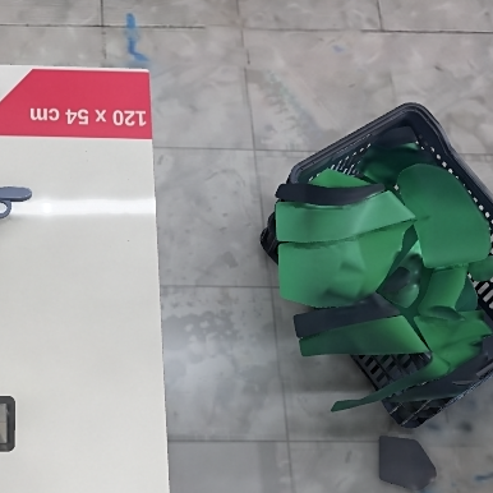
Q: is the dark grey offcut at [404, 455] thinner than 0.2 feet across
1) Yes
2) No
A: 2
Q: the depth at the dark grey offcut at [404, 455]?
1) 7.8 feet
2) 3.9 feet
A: 1
